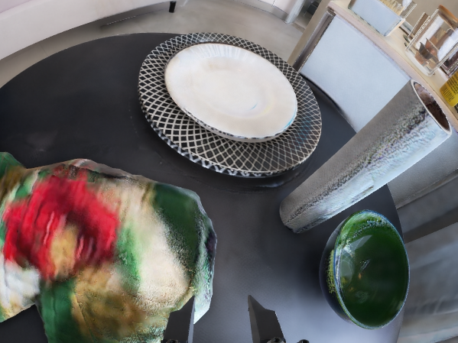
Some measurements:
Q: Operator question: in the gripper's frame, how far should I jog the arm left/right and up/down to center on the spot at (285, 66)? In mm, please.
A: In the end effector's frame, pointing the fingers straight at the spot at (285, 66) calls for a shift of 121 mm right and 265 mm up.
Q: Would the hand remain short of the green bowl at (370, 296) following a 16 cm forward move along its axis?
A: No
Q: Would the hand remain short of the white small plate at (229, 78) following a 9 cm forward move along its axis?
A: Yes
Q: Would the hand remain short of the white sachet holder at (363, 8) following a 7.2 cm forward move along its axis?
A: Yes
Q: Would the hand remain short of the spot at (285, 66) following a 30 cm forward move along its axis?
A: No
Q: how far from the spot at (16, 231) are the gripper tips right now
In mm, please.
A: Looks like 208 mm.
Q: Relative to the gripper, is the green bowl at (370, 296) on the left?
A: No
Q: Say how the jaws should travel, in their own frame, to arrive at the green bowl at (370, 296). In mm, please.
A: Shift 186 mm right, 67 mm down and 67 mm forward.
